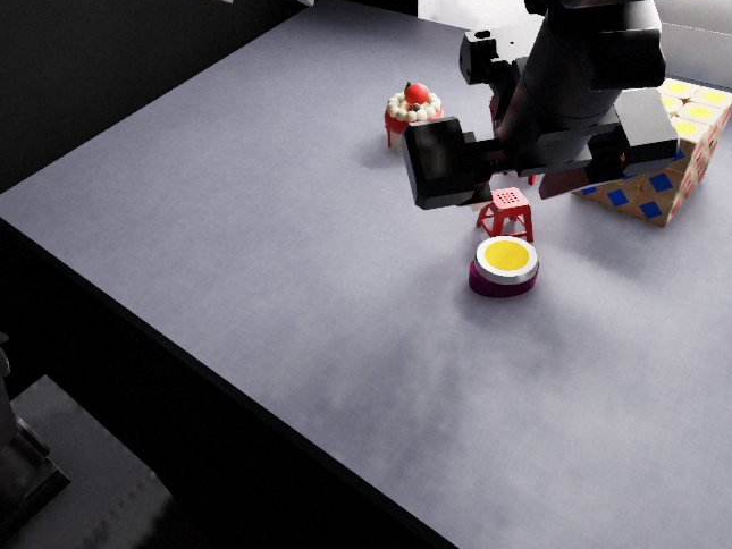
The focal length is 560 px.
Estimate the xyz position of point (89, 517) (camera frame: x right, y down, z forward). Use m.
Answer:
(-0.179, 0.157, 0.350)

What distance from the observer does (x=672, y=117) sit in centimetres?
46.9

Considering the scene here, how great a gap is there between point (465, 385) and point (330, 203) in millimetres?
242

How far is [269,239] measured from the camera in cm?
52.4

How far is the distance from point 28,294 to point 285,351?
49.9 cm

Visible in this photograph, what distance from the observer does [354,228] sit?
52.6cm

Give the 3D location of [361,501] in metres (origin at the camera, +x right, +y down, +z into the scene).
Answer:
(-0.010, 0.450, 1.096)

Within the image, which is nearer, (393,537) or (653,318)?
(653,318)

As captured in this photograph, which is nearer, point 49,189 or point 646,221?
point 646,221

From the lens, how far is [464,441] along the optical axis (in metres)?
0.367

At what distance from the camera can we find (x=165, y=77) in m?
0.787

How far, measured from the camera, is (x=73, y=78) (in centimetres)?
67.7

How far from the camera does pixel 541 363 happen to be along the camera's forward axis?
1.328 feet

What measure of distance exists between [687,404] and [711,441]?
2.7cm

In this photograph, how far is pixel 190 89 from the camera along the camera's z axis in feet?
2.494

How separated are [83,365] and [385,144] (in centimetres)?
59.4

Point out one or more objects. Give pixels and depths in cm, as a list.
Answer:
- purple cylinder (473, 279): 44.8 cm
- red toy stool (516, 203): 46.9 cm

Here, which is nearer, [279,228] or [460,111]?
[279,228]
